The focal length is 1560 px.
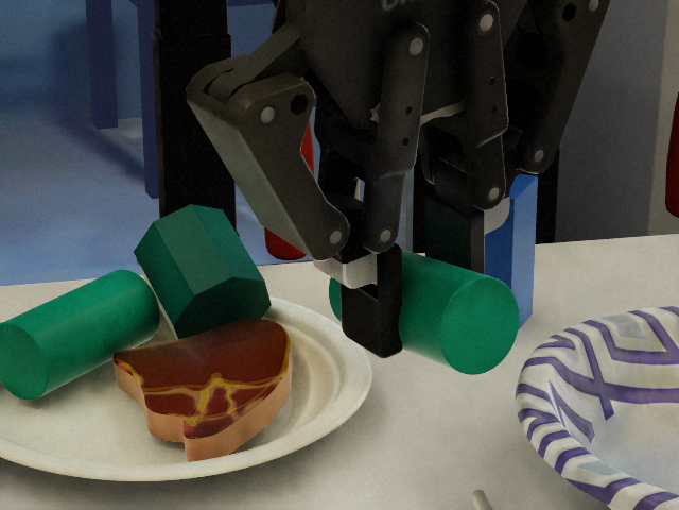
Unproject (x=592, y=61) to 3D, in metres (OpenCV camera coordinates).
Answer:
(0.333, -0.254, 2.045)

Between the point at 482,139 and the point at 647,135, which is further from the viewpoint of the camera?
the point at 647,135

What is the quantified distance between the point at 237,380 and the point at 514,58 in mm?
148

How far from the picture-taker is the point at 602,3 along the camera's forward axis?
46.2cm

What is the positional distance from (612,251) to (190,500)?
0.275m

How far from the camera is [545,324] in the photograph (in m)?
0.622

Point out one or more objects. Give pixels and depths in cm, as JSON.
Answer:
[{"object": "round green block", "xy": [442, 309], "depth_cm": 44.5}]

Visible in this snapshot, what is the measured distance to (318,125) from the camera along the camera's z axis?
44.7cm

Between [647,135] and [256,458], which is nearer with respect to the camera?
[256,458]

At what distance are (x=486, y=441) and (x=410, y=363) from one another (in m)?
0.065

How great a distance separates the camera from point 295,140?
16.01 inches

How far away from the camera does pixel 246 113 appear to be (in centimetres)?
39.4

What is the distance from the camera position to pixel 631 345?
53.1 centimetres

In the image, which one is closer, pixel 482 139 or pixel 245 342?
pixel 482 139

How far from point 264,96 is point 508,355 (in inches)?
9.10

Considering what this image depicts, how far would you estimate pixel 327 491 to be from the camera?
0.501m

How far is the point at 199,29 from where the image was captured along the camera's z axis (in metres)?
1.562

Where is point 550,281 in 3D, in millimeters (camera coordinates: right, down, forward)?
(90, 11, 664)
